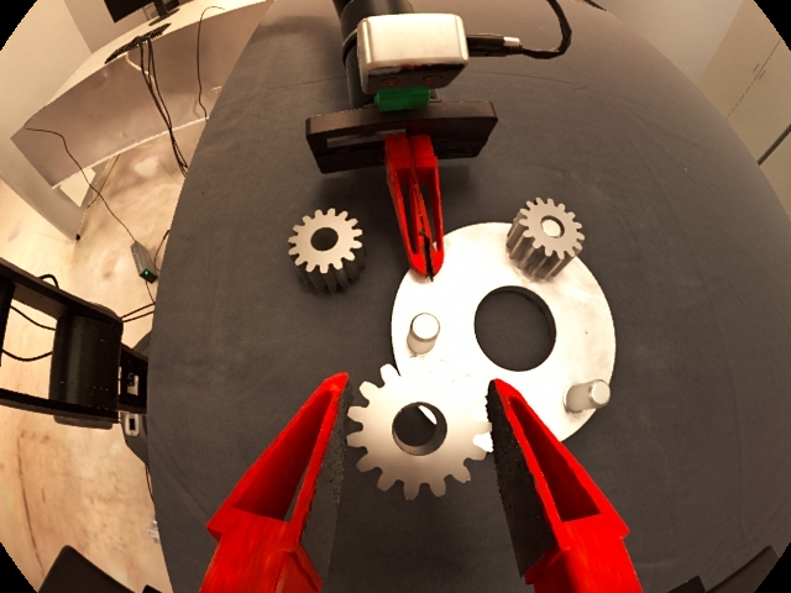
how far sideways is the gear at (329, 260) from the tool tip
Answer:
Left 5 centimeters
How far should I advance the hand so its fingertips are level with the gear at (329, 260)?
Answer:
8 centimeters
